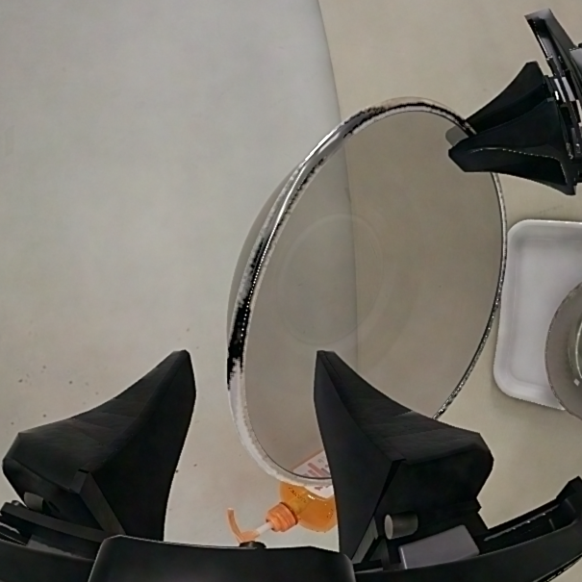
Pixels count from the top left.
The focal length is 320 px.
relative depth the surface at [515, 393] wrt the surface at [49, 532]:
26 centimetres
relative depth the surface at [346, 82] wrt the surface at [146, 464]:
33 centimetres
relative depth the surface at [501, 106] wrt the surface at [331, 425]:
3 centimetres
